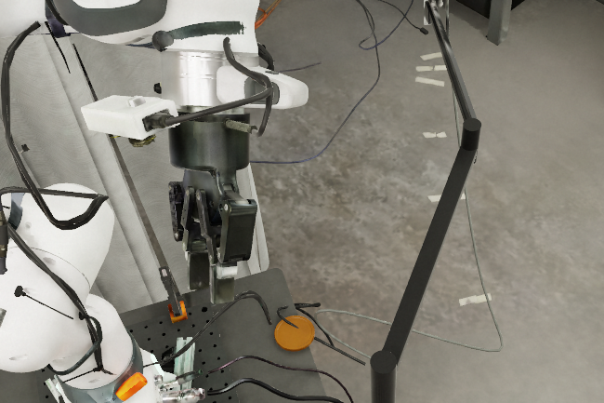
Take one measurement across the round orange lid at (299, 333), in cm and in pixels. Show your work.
Real size ≈ 6.8 cm
Opposite edges: (274, 333), (314, 333)
Size in pixels = 314 - 274 = 40 px
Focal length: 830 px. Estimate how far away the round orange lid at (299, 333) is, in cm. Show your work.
Depth = focal length × real size / size in pixels = 830 × 6.8 / 40 = 141.1 cm
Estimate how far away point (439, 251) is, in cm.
111.9
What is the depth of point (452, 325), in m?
2.393
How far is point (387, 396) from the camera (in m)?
1.038
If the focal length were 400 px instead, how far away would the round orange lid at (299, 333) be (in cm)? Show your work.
Depth = focal length × real size / size in pixels = 400 × 6.8 / 40 = 68.0 cm
